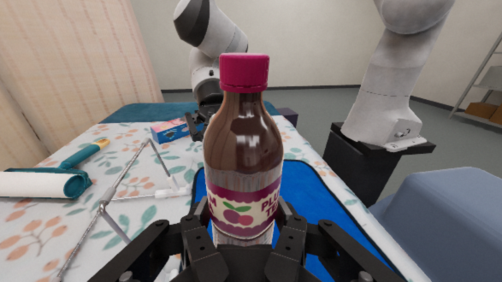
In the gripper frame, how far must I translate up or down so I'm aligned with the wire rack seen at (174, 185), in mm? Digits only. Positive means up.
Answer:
-37
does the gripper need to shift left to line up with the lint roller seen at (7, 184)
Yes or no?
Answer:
yes
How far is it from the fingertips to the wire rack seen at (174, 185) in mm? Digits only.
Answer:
206
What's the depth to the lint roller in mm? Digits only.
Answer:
300
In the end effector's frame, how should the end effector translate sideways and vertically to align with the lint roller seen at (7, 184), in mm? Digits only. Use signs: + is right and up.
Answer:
(-418, -27)
